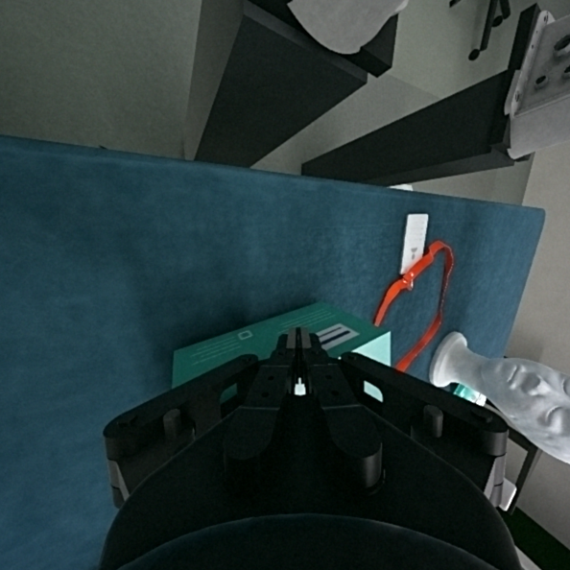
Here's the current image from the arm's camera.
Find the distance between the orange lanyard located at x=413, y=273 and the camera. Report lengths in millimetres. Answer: 318 millimetres
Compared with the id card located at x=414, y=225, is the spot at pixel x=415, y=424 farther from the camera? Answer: No
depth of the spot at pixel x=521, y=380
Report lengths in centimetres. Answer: 34.4 centimetres
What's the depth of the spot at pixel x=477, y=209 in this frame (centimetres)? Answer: 40.3 centimetres
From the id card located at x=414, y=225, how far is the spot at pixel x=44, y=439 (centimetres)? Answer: 45.9 centimetres
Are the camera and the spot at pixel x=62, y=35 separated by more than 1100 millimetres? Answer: No
